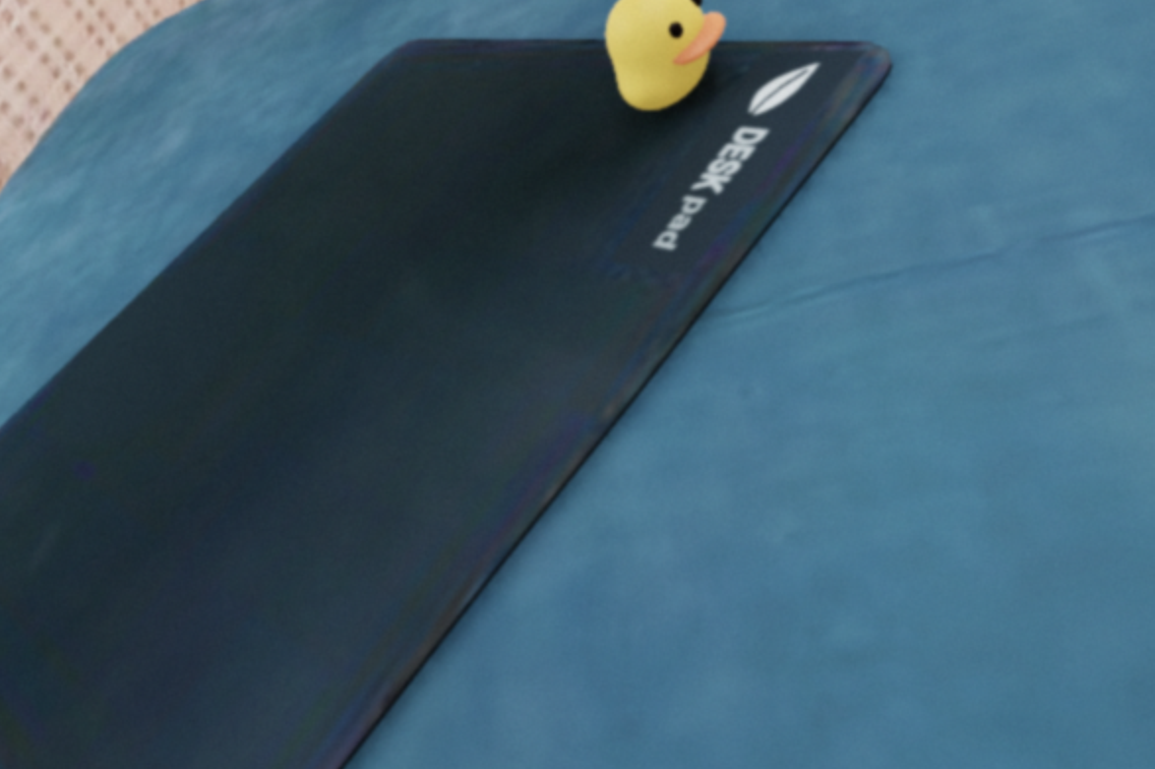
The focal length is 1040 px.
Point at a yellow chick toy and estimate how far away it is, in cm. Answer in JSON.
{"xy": [666, 48], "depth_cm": 30.7}
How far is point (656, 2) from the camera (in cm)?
30.6
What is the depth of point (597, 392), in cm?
25.1
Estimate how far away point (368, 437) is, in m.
0.284
